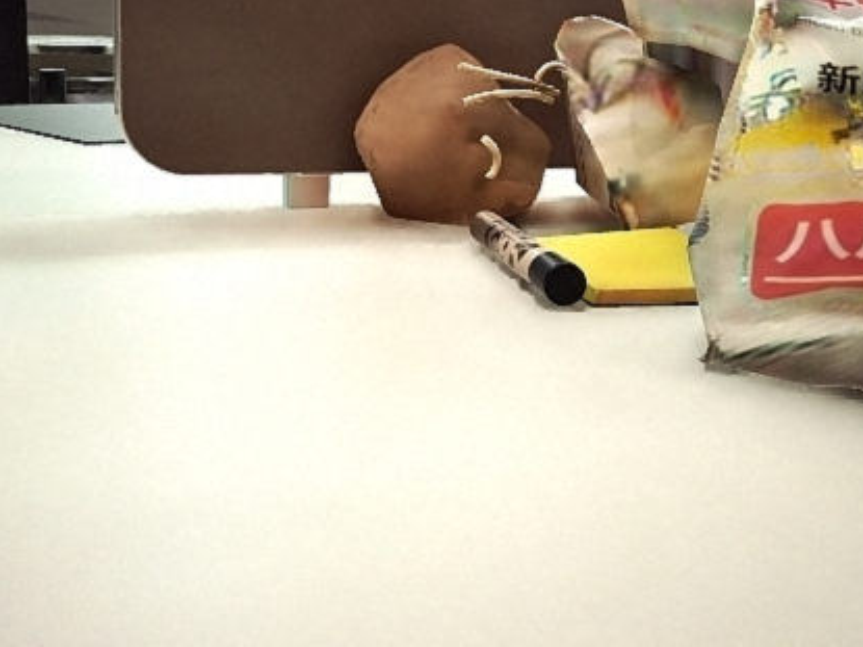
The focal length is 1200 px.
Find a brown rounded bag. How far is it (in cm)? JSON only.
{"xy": [462, 142], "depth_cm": 59.9}
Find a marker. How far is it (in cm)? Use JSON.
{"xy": [539, 271], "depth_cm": 44.1}
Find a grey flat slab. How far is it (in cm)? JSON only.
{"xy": [19, 117], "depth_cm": 110.6}
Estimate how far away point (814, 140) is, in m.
0.360
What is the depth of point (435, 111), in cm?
59.9
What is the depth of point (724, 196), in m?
0.374
